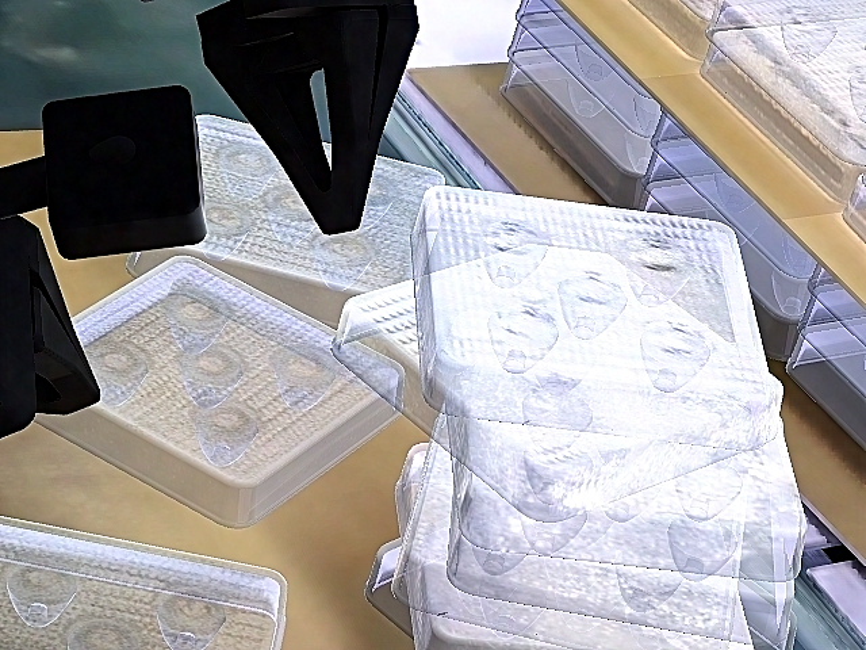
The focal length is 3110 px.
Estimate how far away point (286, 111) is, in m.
1.093
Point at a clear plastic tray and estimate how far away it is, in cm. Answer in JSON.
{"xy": [748, 540], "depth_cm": 90.9}
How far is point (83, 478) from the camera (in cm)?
101.4
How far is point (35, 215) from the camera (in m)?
1.142
